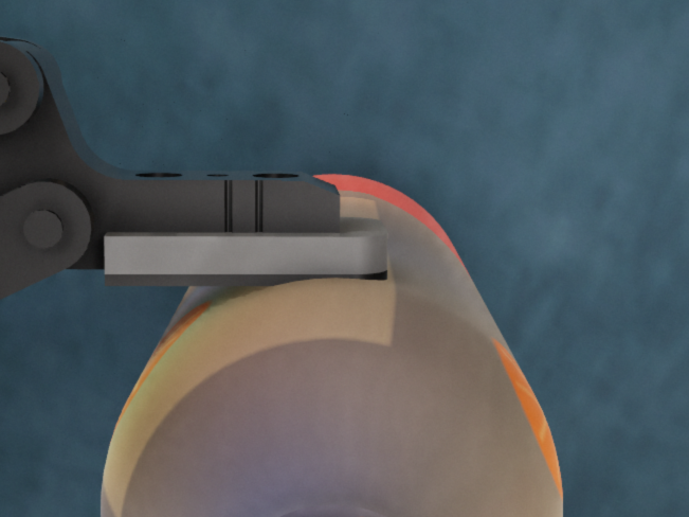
<question>Is the spot at (324, 473) nearer to the camera than the spot at (276, 215), or the other way round?
1. the spot at (276, 215)
2. the spot at (324, 473)</question>
<answer>2</answer>
<question>How far is the spot at (308, 395) from me, looking through this camera?
1. 9.4cm
2. 18.8cm</question>
<answer>2</answer>
<question>Depth to the spot at (310, 277), please.
1. 12.7cm
2. 21.1cm</question>
<answer>2</answer>
<question>I need to know: is the spot at (392, 414) over 41cm from the camera?
1. Yes
2. No</question>
<answer>2</answer>
<question>If I'm looking through this camera, how far away is the spot at (486, 451)?
1. 19.1cm
2. 29.1cm
3. 67.4cm
4. 44.3cm</question>
<answer>1</answer>
<question>Range to the spot at (332, 344)?
1. 19.3cm
2. 11.6cm
3. 4.1cm
4. 6.9cm</question>
<answer>1</answer>
